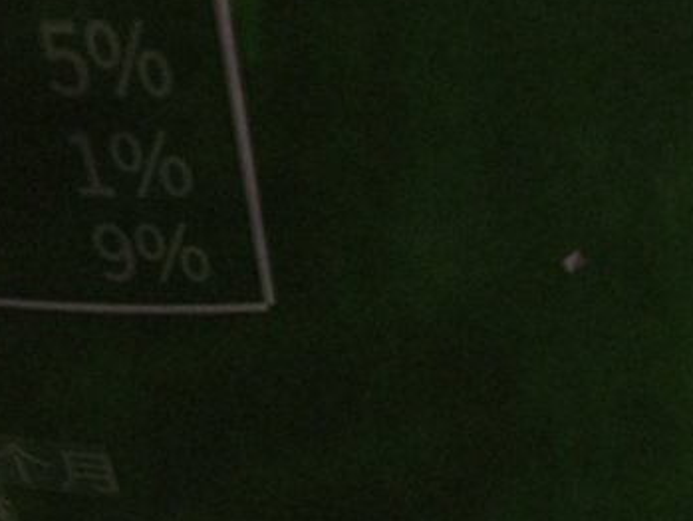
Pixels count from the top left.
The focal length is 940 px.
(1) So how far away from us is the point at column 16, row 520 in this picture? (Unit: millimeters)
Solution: 32 mm
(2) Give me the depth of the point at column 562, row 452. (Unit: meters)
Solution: 0.03 m
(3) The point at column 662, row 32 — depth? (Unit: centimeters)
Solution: 2 cm
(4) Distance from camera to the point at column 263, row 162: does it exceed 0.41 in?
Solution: Yes
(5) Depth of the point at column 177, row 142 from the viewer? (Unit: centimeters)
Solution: 2 cm
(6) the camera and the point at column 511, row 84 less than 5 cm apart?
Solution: Yes
